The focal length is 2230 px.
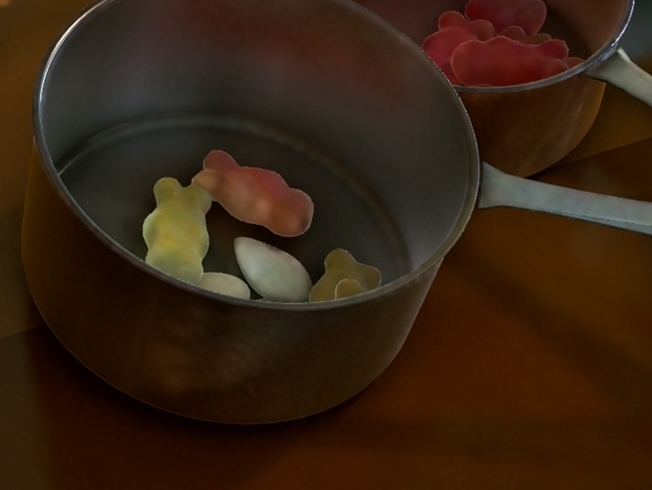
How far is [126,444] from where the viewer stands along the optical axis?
1.379 ft

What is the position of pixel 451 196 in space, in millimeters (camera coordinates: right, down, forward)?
(24, -9, 430)

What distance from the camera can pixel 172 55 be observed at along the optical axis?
0.451m

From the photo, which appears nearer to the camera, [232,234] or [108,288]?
[108,288]

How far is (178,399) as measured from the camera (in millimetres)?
412

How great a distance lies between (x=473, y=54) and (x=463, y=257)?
1.79 inches

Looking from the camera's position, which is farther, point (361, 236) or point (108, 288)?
point (361, 236)

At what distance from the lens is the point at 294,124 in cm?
46.6

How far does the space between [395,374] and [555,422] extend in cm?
3.2

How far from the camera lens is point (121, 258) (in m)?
0.390

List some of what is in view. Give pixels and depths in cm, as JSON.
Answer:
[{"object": "pumpkin seed", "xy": [284, 270], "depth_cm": 44.0}, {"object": "red jelly sweet", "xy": [292, 217], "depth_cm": 44.3}, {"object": "yellow jelly sweet", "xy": [176, 224], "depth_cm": 43.4}]

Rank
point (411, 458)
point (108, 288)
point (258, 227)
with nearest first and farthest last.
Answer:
point (108, 288)
point (411, 458)
point (258, 227)

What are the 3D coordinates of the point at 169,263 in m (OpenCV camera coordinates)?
(-0.030, 0.004, 0.429)

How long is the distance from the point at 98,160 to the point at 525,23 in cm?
10.3

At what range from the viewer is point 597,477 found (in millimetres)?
425

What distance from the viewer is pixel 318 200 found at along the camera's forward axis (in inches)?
18.09

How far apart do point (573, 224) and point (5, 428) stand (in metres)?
0.128

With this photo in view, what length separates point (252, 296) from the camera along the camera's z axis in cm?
43.9
